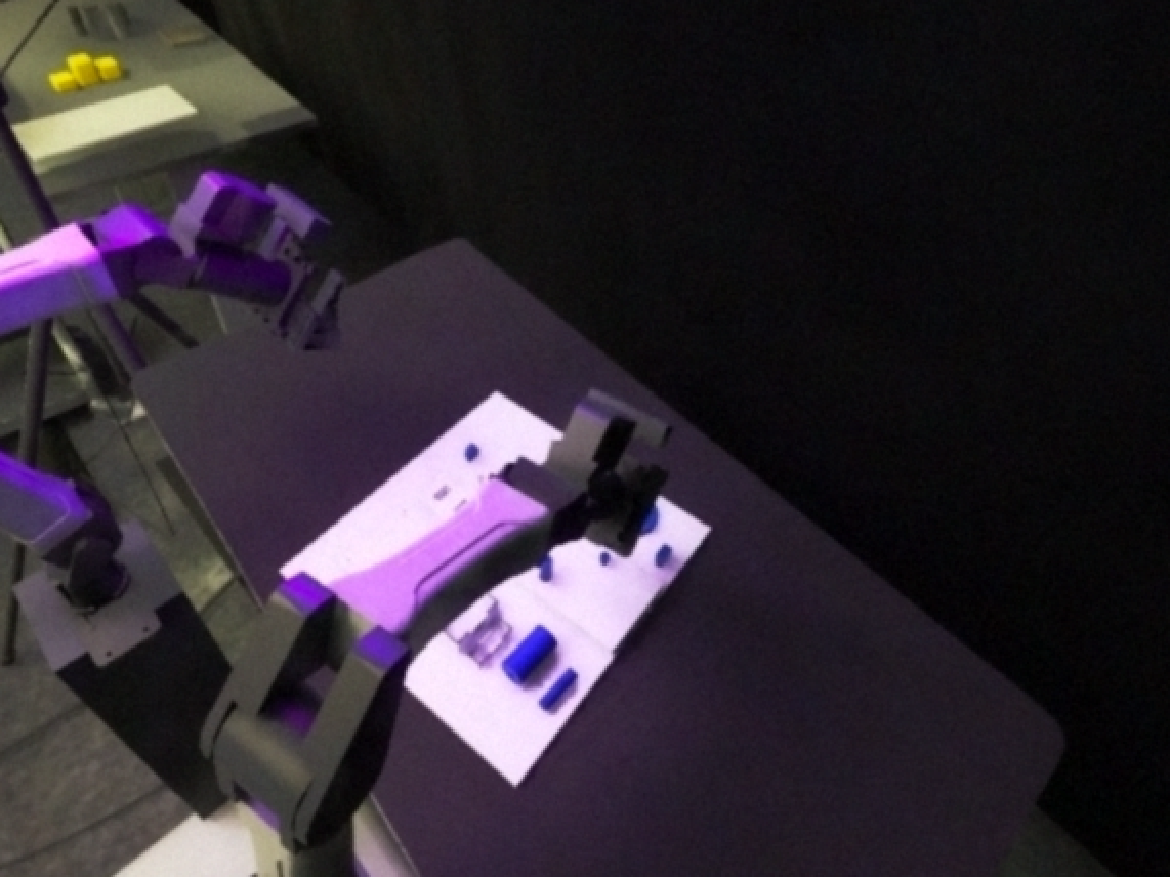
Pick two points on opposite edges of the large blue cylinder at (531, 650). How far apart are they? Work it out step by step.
Real span: about 6.5 cm
Edges: (508, 677), (550, 631)
Span in pixels = sqrt((550 - 508)^2 + (677 - 631)^2) = 62 px
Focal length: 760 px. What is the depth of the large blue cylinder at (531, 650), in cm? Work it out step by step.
Distance = focal length * real span / span in pixels = 760 * 6.5 / 62 = 79.7 cm
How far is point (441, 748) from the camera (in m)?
0.798
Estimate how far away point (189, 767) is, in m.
1.098
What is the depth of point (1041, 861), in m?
1.426
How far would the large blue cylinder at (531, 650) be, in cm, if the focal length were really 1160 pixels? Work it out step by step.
Distance = focal length * real span / span in pixels = 1160 * 6.5 / 62 = 121.6 cm
